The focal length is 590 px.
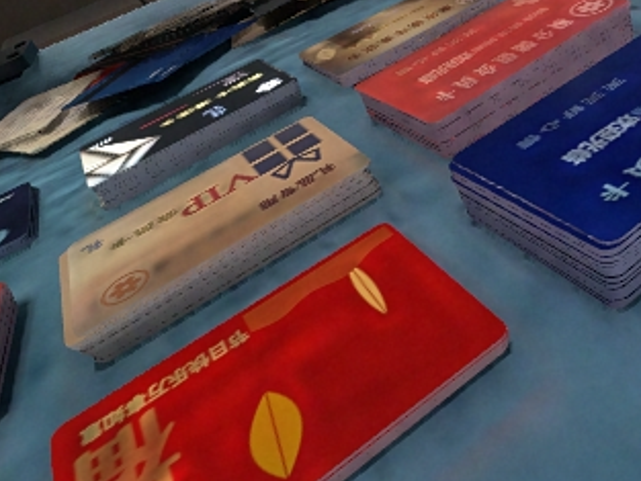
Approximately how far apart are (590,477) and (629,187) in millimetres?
54

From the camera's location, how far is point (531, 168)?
124 millimetres

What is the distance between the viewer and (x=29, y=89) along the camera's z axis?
0.479 metres

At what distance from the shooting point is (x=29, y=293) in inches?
8.73

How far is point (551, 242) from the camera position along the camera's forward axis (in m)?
0.113

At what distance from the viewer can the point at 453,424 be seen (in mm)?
108

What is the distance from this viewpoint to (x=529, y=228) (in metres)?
0.118

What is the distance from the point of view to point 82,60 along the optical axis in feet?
1.625

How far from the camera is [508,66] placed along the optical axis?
0.174 meters

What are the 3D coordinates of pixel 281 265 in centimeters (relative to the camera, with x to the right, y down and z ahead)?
(-0.8, 0.6, 17.2)

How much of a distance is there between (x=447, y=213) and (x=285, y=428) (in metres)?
0.069

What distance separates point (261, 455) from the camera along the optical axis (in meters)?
0.117

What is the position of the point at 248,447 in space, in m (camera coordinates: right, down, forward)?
(-0.011, 0.038, 0.119)

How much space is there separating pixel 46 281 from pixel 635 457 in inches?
7.58

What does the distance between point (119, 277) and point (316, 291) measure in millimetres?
61

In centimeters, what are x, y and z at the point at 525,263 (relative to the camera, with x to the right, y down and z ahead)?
(4.8, 0.5, 12.9)
